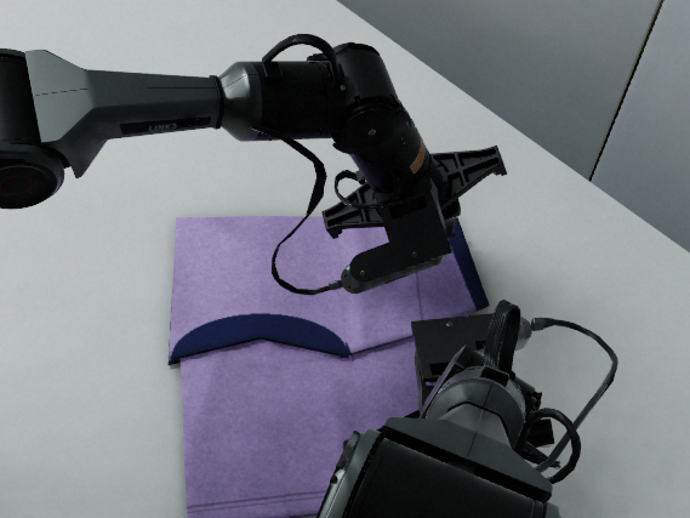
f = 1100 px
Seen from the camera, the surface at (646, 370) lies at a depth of 99 cm.
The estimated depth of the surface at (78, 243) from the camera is 104 cm.
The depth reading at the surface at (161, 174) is 108 cm.
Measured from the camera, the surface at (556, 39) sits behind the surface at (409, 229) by 33 cm.
